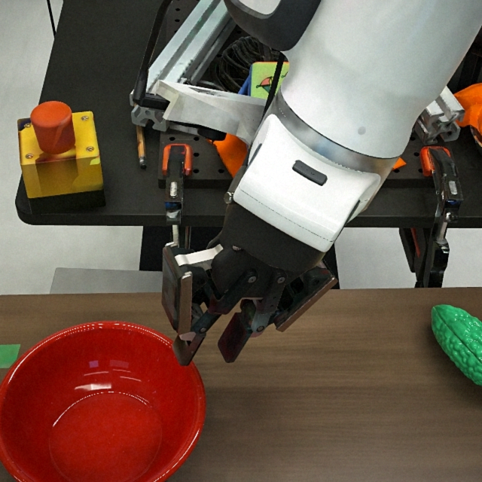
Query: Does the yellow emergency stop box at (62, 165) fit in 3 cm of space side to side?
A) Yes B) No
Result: B
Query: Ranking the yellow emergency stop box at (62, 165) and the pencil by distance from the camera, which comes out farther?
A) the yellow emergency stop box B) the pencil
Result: B
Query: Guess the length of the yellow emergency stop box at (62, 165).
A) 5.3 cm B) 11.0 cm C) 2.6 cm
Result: B
